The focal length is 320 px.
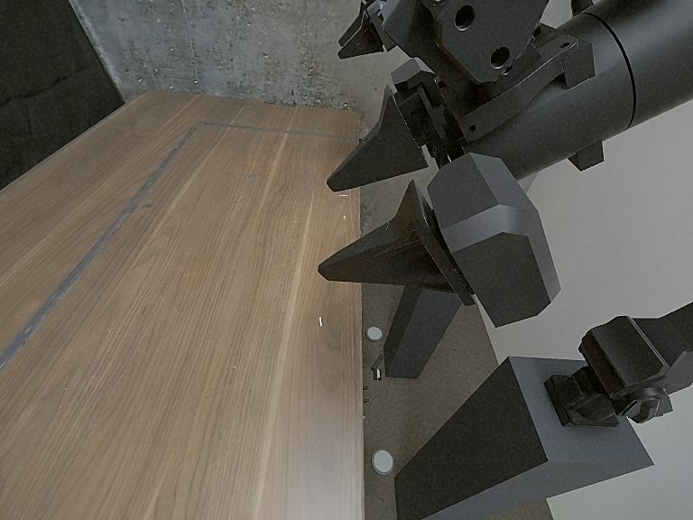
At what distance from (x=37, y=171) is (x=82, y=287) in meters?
0.409

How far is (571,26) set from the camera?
13.3 centimetres

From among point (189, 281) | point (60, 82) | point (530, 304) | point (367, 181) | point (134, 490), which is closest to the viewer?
point (530, 304)

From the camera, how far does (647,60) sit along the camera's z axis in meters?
0.120

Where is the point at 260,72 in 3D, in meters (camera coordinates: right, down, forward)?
(-0.289, -0.628, 1.058)

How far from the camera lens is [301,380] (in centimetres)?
42.6

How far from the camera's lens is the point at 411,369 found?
130.1 cm

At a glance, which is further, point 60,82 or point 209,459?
point 60,82

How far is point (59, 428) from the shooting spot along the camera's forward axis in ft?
1.181

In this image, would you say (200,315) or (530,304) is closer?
(530,304)

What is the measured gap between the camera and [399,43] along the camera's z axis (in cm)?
11.9

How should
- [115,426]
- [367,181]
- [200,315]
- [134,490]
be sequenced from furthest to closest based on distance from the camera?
1. [200,315]
2. [115,426]
3. [134,490]
4. [367,181]

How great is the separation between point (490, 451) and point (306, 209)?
1.845 ft

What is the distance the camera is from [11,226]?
57.4 centimetres

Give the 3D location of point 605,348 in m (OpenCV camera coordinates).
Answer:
(0.282, 0.096, 0.343)

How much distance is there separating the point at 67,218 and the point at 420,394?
4.192 feet

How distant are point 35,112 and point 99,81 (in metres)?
0.294

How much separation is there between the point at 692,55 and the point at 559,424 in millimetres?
451

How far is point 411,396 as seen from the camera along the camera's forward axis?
1306 mm

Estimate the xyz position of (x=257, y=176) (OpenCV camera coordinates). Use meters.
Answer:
(-0.217, -0.204, 0.770)

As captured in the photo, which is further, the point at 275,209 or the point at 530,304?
the point at 275,209

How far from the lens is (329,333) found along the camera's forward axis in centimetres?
48.1

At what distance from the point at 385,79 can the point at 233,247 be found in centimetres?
82.3
